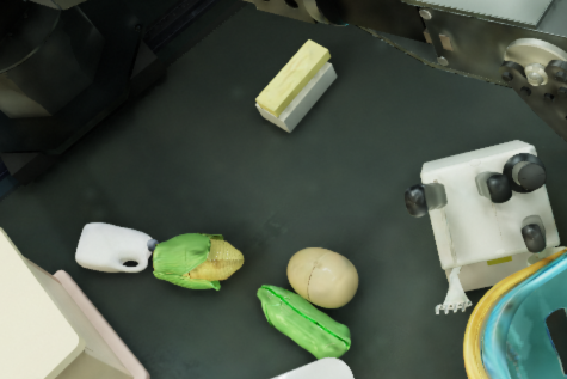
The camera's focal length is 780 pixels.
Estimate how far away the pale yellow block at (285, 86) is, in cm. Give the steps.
True span ~ 7.7 cm
Opposite edges: (265, 109), (321, 46)
Span in the image = sqrt((321 - 265)**2 + (109 - 46)**2) = 84 px
Depth = focal length * true span / span in the image = 780 * 7.7 / 84 = 71.5 cm
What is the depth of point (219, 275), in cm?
63.8
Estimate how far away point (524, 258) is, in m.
0.541
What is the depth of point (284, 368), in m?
0.610
